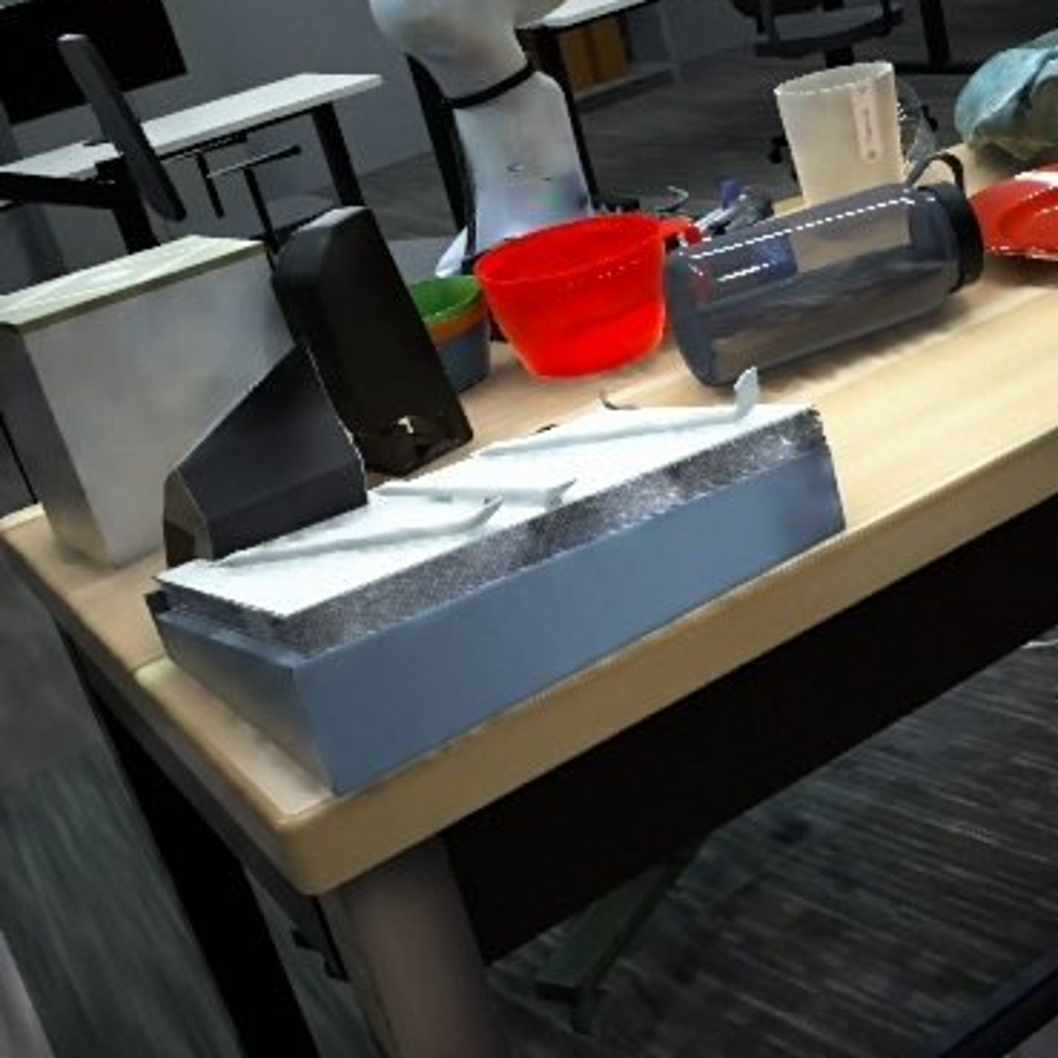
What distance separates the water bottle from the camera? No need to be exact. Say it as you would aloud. Forty-one inches
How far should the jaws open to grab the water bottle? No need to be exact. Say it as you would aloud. Three inches
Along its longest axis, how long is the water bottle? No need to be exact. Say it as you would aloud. Eight inches
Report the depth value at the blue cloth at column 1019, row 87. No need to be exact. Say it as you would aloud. Fifty-four inches
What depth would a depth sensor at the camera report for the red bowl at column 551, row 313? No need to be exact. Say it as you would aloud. Forty-three inches
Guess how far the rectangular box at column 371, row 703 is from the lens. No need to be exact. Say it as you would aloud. Twenty-seven inches
